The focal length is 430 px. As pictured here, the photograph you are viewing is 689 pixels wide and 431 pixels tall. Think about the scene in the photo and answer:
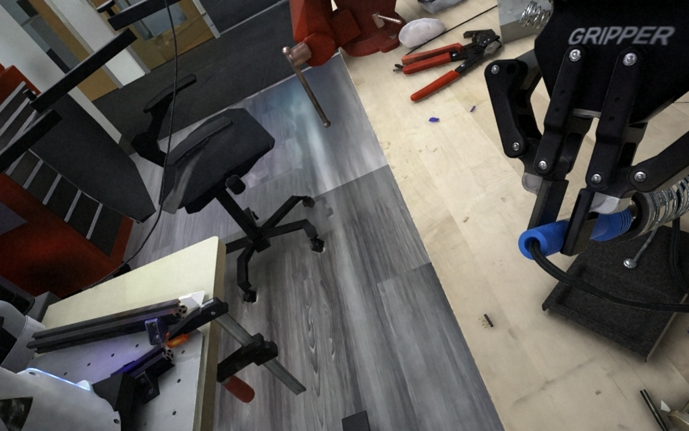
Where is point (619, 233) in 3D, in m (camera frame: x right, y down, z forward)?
(0.180, 0.012, 0.283)

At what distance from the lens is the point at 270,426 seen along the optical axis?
4.776ft

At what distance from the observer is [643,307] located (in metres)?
0.204

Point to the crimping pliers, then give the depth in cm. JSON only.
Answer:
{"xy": [475, 35], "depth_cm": 74.9}

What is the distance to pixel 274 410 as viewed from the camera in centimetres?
149.0

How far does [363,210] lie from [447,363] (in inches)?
32.62

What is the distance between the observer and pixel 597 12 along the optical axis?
213mm

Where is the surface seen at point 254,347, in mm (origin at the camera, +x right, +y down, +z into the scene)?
(-128, 186, 609)

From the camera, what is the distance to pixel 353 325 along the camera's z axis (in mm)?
1592

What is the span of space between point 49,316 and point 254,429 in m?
0.935

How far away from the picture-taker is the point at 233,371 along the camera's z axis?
633 millimetres

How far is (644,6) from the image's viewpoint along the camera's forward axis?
197 mm

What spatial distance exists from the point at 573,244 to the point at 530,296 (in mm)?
196

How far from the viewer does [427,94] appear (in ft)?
2.294

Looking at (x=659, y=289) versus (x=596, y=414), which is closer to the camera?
(x=596, y=414)

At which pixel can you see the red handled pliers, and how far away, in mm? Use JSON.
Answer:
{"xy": [409, 69], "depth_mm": 762}

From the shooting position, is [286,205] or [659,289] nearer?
[659,289]

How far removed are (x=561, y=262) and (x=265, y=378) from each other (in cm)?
138.6

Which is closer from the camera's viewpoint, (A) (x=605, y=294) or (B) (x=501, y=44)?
(A) (x=605, y=294)
